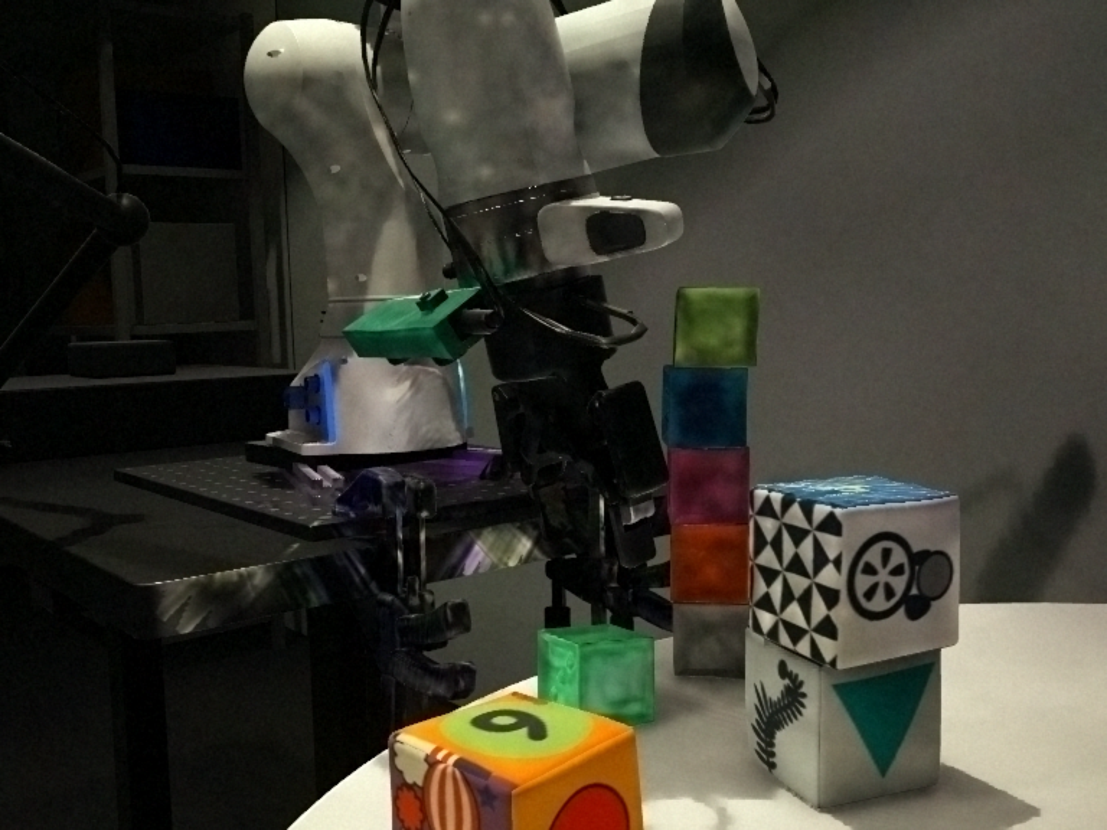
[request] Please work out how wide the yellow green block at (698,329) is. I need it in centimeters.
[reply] 5.5 centimetres
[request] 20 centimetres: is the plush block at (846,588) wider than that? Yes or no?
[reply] No
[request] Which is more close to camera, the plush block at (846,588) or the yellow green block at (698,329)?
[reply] The plush block
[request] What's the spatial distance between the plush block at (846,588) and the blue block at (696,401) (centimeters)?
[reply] 23.9 centimetres
